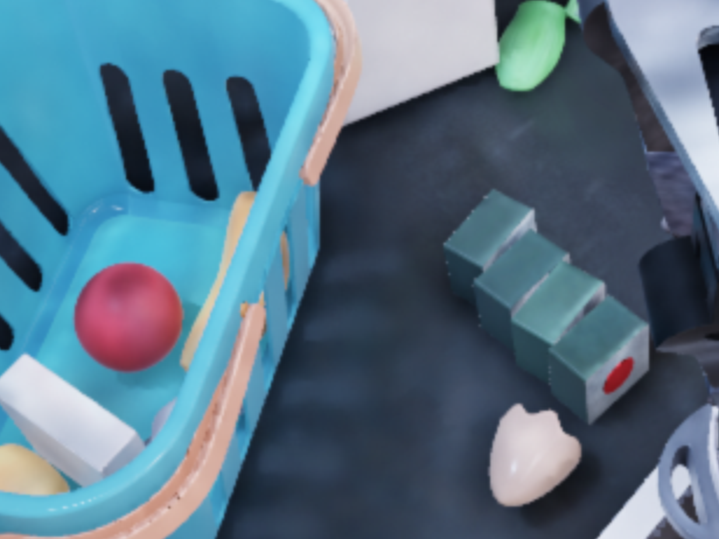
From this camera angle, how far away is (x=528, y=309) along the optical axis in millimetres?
552

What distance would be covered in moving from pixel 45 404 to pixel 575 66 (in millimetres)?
306

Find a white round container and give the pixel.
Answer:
[696, 435]

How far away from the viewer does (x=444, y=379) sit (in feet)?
1.913

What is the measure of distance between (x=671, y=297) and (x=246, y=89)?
487 millimetres

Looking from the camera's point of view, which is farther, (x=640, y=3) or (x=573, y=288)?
(x=573, y=288)

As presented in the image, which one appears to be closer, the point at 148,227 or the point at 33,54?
the point at 33,54

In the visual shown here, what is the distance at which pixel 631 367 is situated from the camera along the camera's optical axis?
551 mm

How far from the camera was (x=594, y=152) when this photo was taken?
640 millimetres

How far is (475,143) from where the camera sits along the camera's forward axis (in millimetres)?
656

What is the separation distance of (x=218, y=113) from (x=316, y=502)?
0.177 meters

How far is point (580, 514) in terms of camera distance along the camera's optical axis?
1.760 feet

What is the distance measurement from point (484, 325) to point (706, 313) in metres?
0.356

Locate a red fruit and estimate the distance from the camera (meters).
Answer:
(129, 295), 0.576 meters

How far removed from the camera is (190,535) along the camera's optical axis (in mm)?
517

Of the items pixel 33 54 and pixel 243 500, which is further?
pixel 33 54

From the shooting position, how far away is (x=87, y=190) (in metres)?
0.658

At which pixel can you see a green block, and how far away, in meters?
(535, 257), 0.566 meters

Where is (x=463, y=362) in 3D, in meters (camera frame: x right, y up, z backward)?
(0.045, -0.040, -0.586)

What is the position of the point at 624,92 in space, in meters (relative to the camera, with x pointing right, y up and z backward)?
(0.129, 0.087, -0.659)
